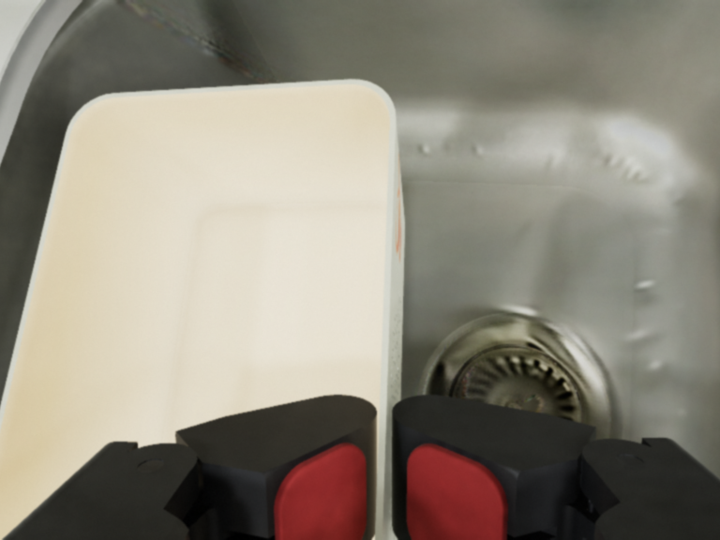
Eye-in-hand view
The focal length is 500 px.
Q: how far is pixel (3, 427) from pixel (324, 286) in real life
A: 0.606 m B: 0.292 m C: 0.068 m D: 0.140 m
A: D: 0.140 m
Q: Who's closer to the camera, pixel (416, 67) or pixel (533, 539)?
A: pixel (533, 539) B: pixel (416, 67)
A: A: pixel (533, 539)
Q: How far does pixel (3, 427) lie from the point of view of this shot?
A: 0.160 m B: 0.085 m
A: A: 0.160 m
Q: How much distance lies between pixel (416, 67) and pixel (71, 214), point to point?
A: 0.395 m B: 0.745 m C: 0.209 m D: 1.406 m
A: C: 0.209 m
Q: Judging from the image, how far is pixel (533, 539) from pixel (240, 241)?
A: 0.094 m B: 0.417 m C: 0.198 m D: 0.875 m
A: C: 0.198 m
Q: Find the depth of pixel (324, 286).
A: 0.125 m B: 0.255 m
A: B: 0.255 m
